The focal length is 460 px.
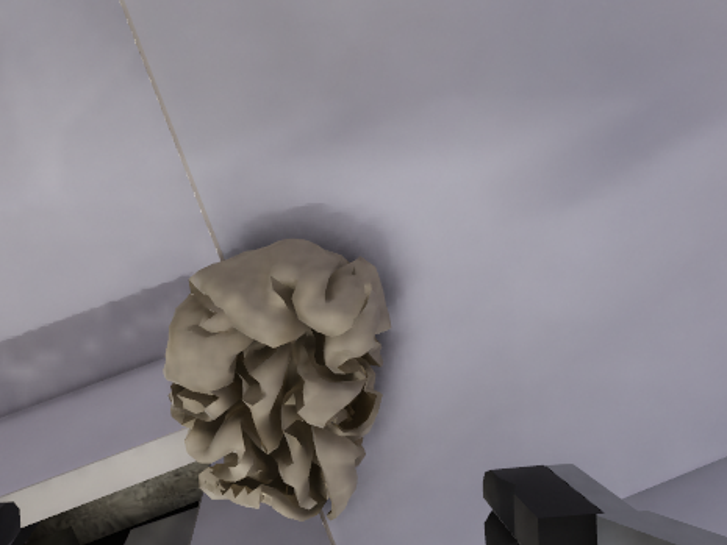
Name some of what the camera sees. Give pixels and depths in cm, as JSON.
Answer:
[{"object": "beige cloth", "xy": [252, 394], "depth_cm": 13.1}]

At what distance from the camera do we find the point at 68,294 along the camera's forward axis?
0.296 meters

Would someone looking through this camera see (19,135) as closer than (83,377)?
Yes

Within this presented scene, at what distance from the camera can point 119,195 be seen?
0.292 metres

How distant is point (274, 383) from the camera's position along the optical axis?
0.422ft

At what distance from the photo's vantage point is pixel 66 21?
268mm

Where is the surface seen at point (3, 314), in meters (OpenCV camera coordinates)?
(-0.249, 0.028, 0.290)

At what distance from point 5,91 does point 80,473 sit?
249 mm

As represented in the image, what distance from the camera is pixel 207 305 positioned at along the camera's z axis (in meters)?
0.124

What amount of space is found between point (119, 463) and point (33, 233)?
188 millimetres

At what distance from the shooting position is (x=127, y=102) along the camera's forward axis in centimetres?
28.4

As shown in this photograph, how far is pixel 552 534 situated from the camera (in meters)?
0.070

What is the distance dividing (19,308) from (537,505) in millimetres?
342

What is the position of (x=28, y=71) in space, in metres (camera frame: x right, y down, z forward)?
(-0.222, -0.134, 0.269)

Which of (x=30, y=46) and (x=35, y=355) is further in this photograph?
(x=35, y=355)

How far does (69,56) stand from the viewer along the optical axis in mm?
272

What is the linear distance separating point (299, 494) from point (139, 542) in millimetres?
1222

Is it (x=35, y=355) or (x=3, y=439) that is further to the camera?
(x=35, y=355)
